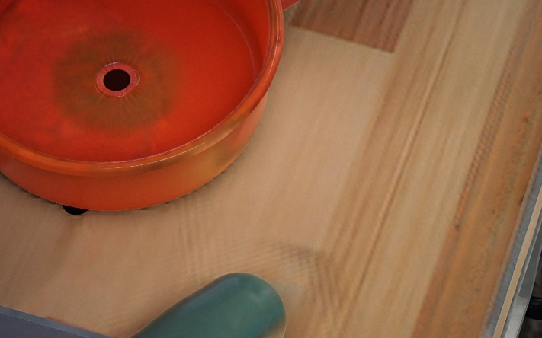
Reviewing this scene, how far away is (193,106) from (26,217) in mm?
54

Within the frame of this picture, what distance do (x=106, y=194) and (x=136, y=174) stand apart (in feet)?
0.04

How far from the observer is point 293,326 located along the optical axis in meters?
0.48

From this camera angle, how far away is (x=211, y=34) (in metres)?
0.53

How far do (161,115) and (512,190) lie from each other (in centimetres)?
9.5

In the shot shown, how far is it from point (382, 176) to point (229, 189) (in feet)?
0.13

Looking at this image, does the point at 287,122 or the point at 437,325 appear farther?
the point at 287,122

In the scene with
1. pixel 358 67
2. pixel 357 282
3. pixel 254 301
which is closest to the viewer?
pixel 254 301

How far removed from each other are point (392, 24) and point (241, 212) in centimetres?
7.4

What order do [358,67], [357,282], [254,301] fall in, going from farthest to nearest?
[358,67] → [357,282] → [254,301]

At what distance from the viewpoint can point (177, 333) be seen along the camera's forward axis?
451mm

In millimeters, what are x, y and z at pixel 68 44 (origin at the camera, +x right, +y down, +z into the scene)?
(-56, -34, 524)

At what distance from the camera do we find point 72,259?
491 mm

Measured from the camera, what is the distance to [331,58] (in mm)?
525

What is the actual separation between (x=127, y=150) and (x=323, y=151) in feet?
0.17

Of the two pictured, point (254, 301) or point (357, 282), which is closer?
point (254, 301)

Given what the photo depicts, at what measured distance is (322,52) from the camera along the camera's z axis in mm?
526

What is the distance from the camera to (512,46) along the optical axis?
0.53 meters

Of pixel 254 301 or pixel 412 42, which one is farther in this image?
pixel 412 42

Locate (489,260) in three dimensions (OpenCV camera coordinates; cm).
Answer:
(5.6, 2.4, 49.0)

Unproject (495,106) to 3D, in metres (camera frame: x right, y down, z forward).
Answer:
(0.061, -0.017, 0.515)

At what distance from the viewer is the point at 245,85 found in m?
0.52

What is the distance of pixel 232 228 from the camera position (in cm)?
49.5
